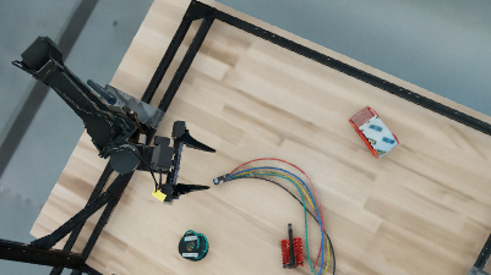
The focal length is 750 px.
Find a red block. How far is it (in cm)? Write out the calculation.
Position in the image: (299, 247)
Edge pixels: (297, 238), (299, 266)
Size in pixels = √((299 - 297)² + (266 - 238)²) = 28 px
Real size ≈ 6.7 cm
Depth = focal length × real size / size in pixels = 750 × 6.7 / 28 = 179.5 cm
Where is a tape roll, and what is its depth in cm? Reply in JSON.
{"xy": [370, 126], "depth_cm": 170.9}
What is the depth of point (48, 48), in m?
1.679
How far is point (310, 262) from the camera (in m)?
1.770
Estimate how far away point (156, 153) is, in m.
1.605
